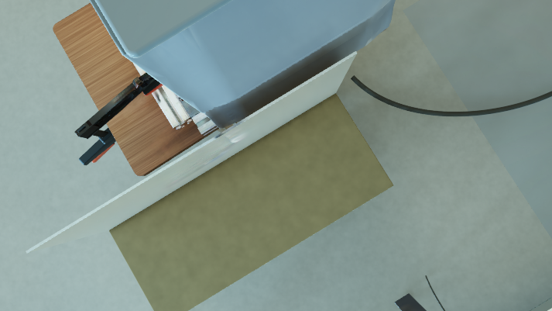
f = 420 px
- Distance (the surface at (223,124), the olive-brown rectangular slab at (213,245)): 339 mm
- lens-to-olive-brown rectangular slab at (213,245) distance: 983 mm
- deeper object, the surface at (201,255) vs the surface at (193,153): The surface at (201,255)
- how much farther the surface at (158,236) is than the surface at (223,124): 208 mm
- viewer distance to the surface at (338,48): 745 mm
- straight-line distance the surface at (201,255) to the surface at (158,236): 111 mm
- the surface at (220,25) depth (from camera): 407 mm
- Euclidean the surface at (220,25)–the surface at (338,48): 382 mm
